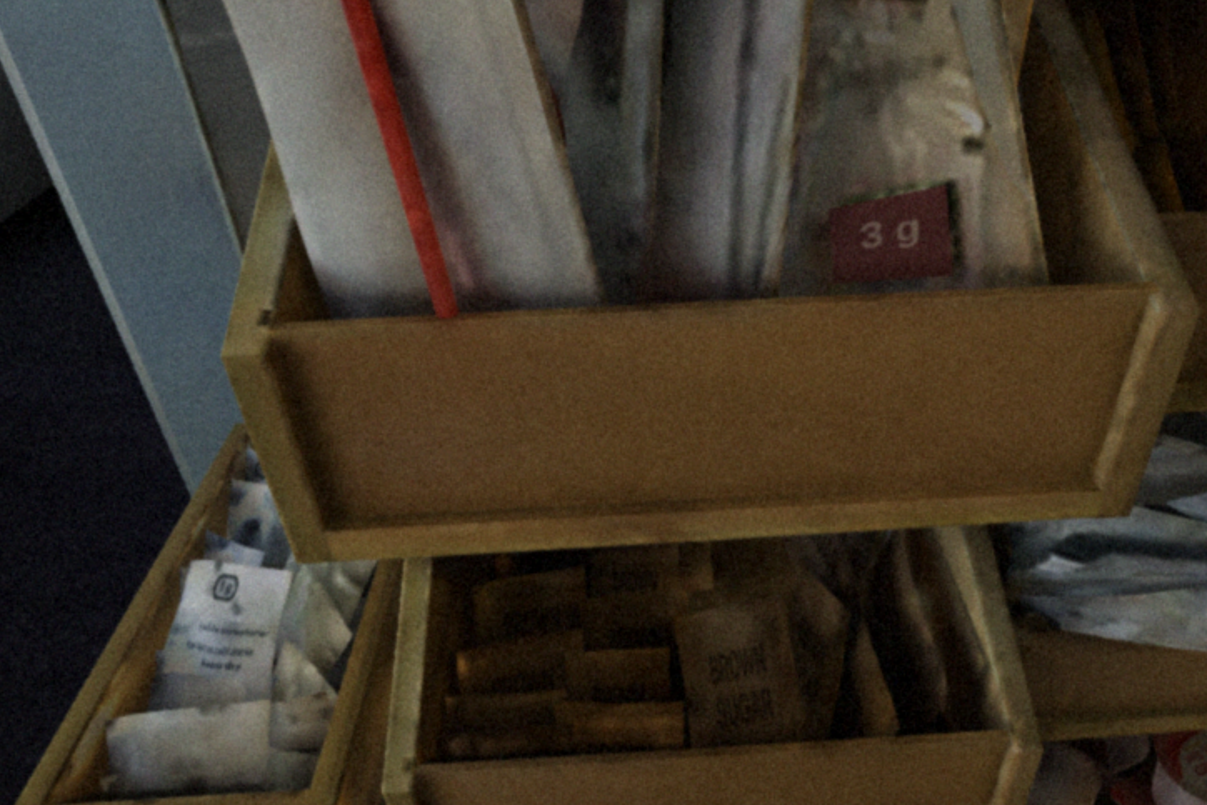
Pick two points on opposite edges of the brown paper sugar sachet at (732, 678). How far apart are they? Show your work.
Actual span ≈ 3.0 cm
Edges: (685, 688), (794, 667)
Span in pixels = √((794 − 685)² + (688 − 667)²) = 111 px
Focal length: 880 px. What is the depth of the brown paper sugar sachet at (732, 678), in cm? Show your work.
Depth = focal length × actual span ÷ span in pixels = 880 × 3.0 ÷ 111 = 23.8 cm
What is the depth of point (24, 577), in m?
1.66
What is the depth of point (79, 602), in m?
1.60
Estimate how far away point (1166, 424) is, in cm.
30.6
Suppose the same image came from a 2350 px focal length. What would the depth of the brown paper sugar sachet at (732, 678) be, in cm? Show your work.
Depth = focal length × actual span ÷ span in pixels = 2350 × 3.0 ÷ 111 = 63.5 cm
